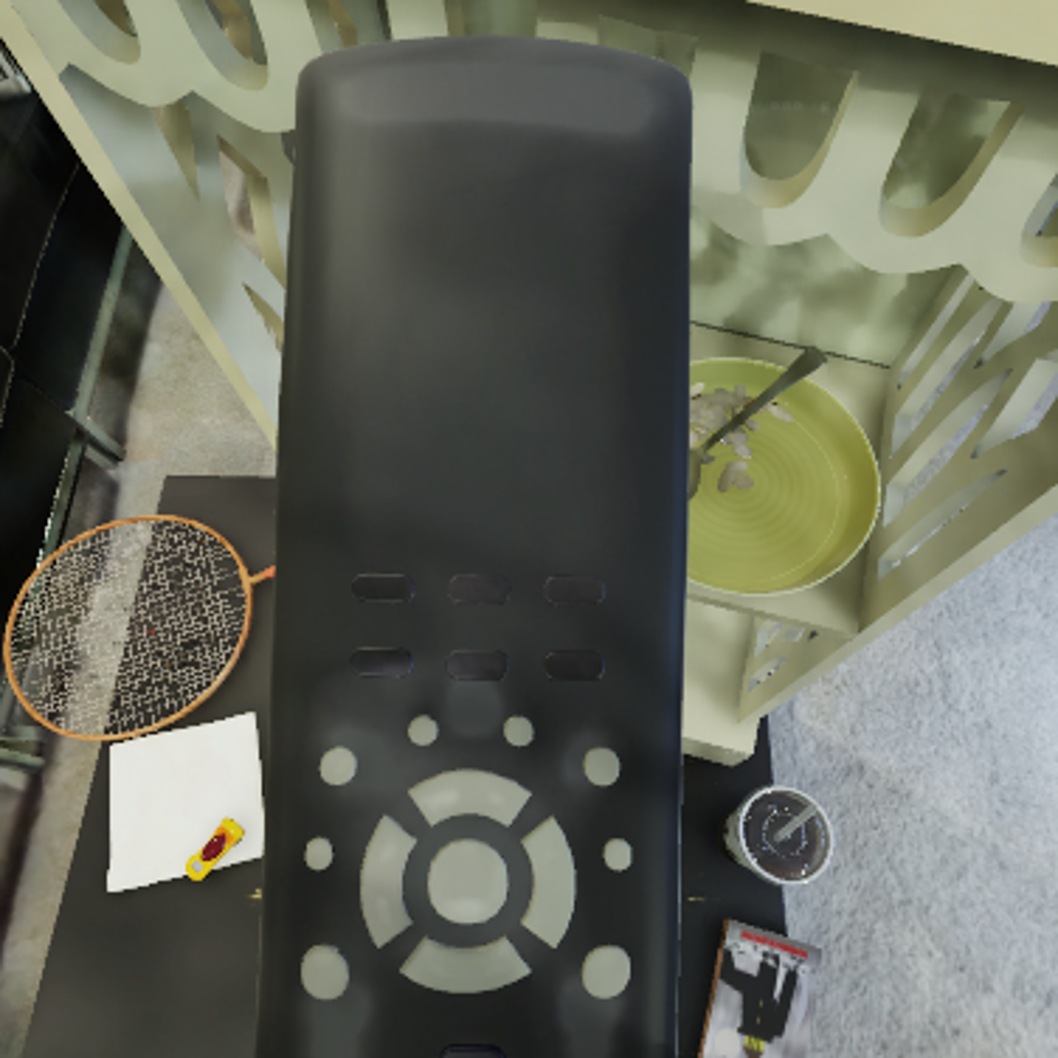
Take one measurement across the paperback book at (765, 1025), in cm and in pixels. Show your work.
Real size ≈ 10.9 cm
Endpoints: (706, 1015), (810, 1034)
Size in pixels = √((810 − 706)² + (1034 − 1015)²) = 106 px
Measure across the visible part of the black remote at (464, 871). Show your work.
Real size ≈ 5.4 cm
Endpoints: (262, 866), (680, 878)
Size in pixels = √((680 − 262)² + (878 − 866)²) = 418 px
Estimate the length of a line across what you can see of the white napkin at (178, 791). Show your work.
Real size ≈ 14.9 cm
Endpoints: (165, 731), (193, 855)
Size in pixels = √((193 − 165)² + (855 − 731)²) = 127 px
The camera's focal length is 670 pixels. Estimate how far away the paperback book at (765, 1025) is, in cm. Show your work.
Depth = focal length × real size / size in pixels = 670 × 10.9 / 106 = 68.9 cm
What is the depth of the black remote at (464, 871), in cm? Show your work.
Depth = focal length × real size / size in pixels = 670 × 5.4 / 418 = 8.7 cm
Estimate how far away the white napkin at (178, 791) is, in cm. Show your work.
Depth = focal length × real size / size in pixels = 670 × 14.9 / 127 = 78.6 cm
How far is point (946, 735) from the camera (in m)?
1.227
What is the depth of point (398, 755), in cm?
8.6
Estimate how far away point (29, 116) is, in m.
1.134
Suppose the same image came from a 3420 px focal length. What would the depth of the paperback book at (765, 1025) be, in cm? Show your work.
Depth = focal length × real size / size in pixels = 3420 × 10.9 / 106 = 351.7 cm
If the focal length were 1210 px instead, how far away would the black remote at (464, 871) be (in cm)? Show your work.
Depth = focal length × real size / size in pixels = 1210 × 5.4 / 418 = 15.6 cm
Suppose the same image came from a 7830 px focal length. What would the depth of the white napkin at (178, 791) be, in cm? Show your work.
Depth = focal length × real size / size in pixels = 7830 × 14.9 / 127 = 918.6 cm
